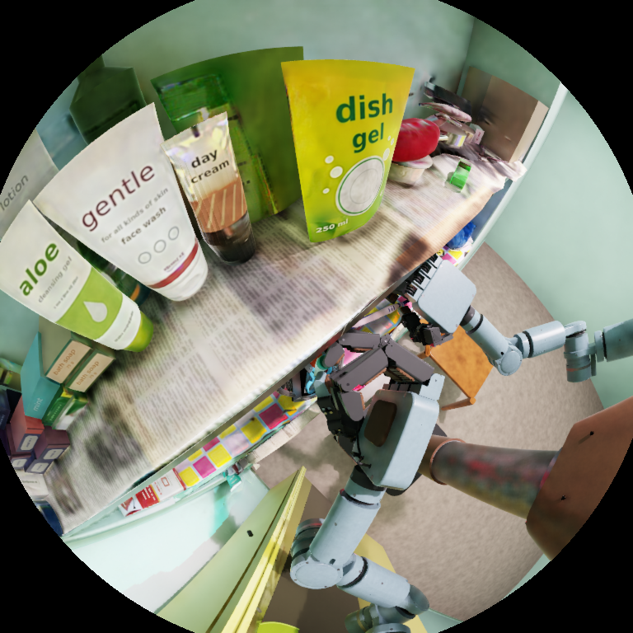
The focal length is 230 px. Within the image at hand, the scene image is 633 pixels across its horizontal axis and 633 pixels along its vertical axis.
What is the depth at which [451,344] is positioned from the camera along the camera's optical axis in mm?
1171

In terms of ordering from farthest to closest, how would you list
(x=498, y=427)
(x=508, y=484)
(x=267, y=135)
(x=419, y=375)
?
(x=498, y=427), (x=508, y=484), (x=419, y=375), (x=267, y=135)

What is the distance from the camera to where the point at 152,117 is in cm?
6.6

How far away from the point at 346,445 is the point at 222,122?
4.187 ft

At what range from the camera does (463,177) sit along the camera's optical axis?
201mm

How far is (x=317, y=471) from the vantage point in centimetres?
125.7

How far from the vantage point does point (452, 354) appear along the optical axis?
3.768ft

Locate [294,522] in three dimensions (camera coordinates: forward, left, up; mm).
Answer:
(634, 82, -771)

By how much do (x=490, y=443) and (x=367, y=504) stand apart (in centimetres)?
182.1

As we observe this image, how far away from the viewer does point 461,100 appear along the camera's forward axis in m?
0.242

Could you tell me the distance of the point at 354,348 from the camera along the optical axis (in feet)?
0.786

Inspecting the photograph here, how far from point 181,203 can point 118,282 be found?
0.276 ft

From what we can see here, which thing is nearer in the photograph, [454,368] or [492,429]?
[454,368]

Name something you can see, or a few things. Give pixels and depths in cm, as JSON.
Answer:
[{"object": "brown cardboard box", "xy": [513, 144], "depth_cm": 23.0}, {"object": "wide white tube", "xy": [131, 199], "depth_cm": 8.7}]

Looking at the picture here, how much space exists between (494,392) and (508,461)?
1.531 m

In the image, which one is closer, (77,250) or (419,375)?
(77,250)

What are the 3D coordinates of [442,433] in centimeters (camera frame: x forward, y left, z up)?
(107.0, -70.9, -66.2)

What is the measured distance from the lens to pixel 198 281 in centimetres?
16.1
